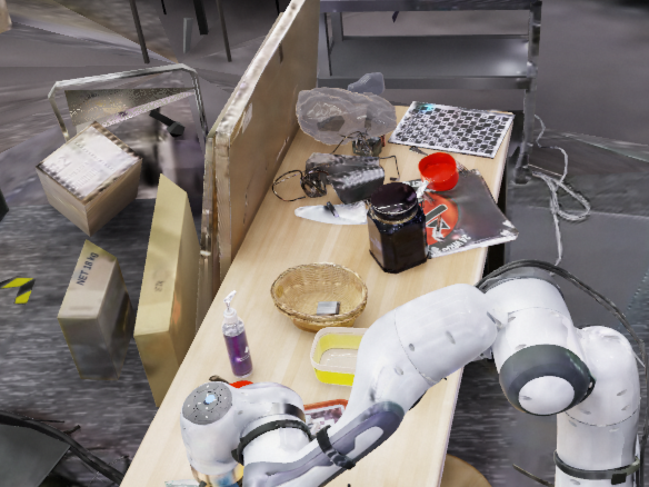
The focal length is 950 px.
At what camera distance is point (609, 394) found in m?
1.247

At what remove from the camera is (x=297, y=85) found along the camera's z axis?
8.696 ft

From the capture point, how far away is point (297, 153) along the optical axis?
265.2 cm

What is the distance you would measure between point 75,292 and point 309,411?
5.310ft

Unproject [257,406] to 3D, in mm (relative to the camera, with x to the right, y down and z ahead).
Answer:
(-94, 226, 1325)

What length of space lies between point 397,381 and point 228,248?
1.146m

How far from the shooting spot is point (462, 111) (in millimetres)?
2719

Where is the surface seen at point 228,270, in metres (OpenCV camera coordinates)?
(-0.234, 0.066, 2.306)

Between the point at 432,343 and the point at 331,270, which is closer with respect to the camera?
the point at 432,343

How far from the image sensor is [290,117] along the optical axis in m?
2.653

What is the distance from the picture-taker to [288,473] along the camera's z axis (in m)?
1.261

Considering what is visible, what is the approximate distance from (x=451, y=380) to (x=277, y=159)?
90.3 centimetres

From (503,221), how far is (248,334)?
2.261 ft

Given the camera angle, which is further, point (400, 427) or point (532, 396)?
point (400, 427)

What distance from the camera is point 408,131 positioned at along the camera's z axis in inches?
105.12

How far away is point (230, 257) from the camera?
2.333m

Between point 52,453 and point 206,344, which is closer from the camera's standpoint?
point 206,344
